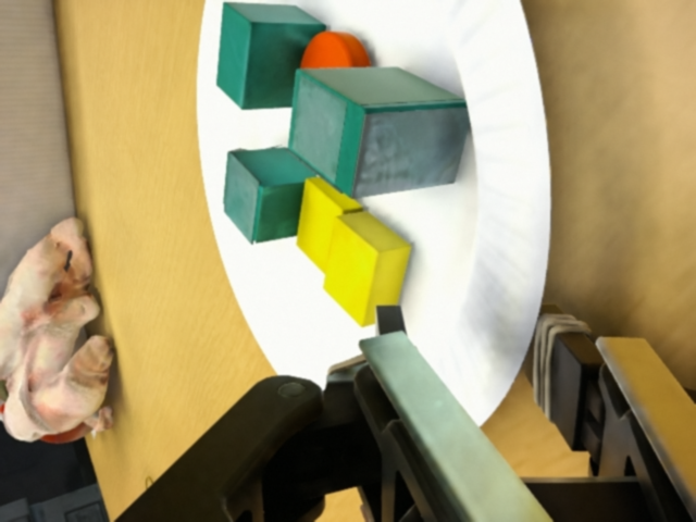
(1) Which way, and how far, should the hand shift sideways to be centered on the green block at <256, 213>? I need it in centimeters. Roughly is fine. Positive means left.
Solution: 7
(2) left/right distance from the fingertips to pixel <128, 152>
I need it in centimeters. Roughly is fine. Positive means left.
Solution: 20
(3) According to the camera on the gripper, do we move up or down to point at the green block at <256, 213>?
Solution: up
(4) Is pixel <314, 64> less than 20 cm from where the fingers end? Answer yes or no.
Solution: Yes
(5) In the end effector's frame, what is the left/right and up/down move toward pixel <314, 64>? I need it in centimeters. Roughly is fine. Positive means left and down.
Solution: 4, -7
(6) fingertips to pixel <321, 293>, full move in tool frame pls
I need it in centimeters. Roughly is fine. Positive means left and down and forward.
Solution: 4, 3, 10
